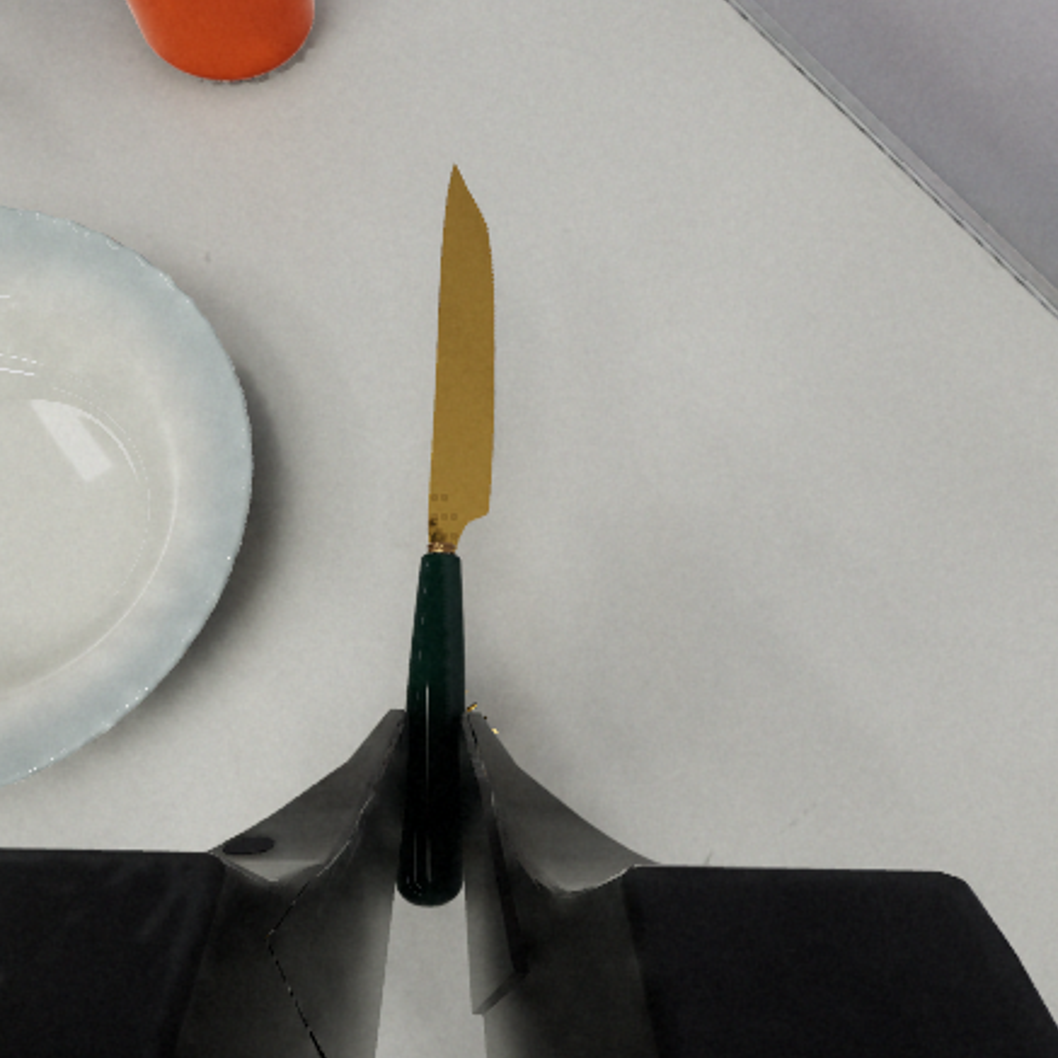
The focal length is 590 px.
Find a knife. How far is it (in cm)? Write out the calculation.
Position in the image: (463, 342)
Opposite edges: (426, 907), (475, 203)
Size in the image = sqrt((475 - 426)**2 + (907 - 203)**2) = 706 px
Physical size ~ 19.2 cm
Depth = focal length * physical size / size in the image = 590 * 19.2 / 706 = 16.0 cm
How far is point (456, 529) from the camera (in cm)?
15.5
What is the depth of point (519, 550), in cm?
24.0
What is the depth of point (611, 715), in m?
0.228
